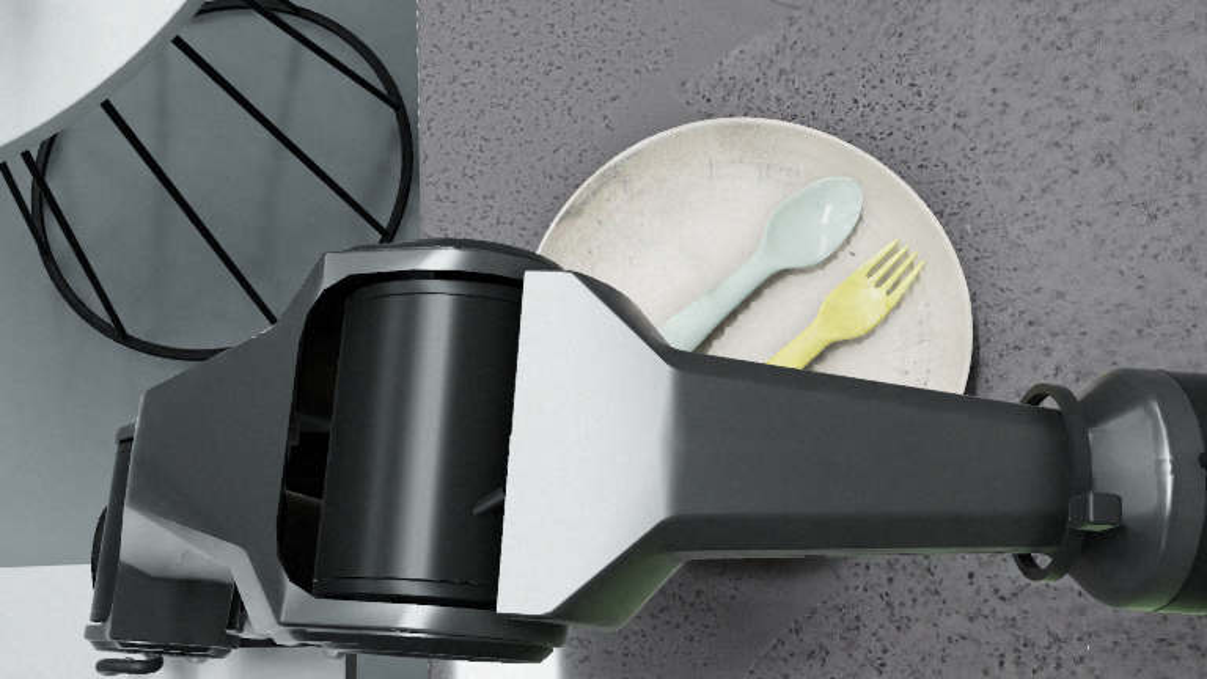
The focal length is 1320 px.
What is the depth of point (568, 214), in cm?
59.7
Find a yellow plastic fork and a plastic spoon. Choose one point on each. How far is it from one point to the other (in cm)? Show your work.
Yellow plastic fork: at (840, 307), depth ≈ 59.1 cm
Plastic spoon: at (833, 216), depth ≈ 60.2 cm
Difference in the image plane ≈ 4.2 cm
Depth difference = 60.2 - 59.1 = 1.1 cm
Straight-line distance = sqrt(difference in the image plane^2 + depth difference^2) = sqrt(4.2^2 + 1.1^2) = 4.3 cm
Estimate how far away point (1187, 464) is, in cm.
28.5
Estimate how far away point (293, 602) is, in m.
0.295
